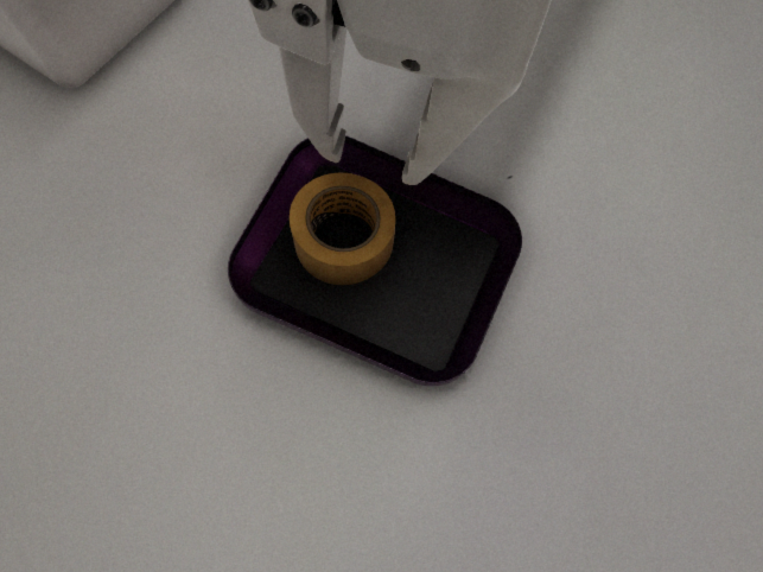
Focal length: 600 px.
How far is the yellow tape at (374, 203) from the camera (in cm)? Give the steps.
Real size ≈ 4.5 cm
Edge pixels: (342, 173), (342, 284)
Size in pixels = 284 − 173 = 111 px
Distance from the camera = focal length × real size ÷ size in pixels = 600 × 4.5 ÷ 111 = 24.3 cm
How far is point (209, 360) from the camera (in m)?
0.24
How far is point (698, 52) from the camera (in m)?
0.31
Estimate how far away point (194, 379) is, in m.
0.23
